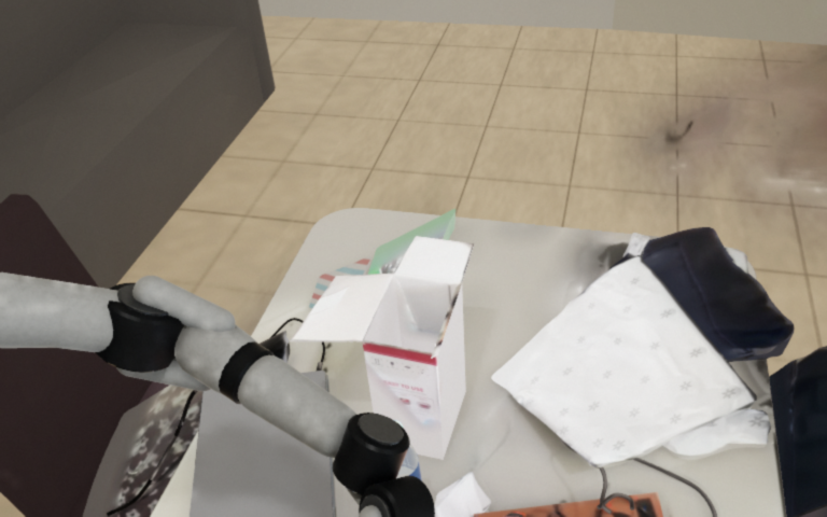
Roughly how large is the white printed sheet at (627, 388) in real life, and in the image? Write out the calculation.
Actual span ≈ 32.7 cm
Edges: (562, 312), (687, 459)
Apparent span = √((687 - 562)² + (459 - 312)²) = 193 px
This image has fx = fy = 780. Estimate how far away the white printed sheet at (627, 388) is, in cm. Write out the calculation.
Depth = focal length · actual span / apparent span = 780 · 32.7 / 193 = 132.2 cm
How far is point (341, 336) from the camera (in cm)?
109.6
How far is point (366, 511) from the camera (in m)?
0.710
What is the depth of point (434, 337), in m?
1.241
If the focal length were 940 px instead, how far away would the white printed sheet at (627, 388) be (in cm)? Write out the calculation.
Depth = focal length · actual span / apparent span = 940 · 32.7 / 193 = 159.3 cm
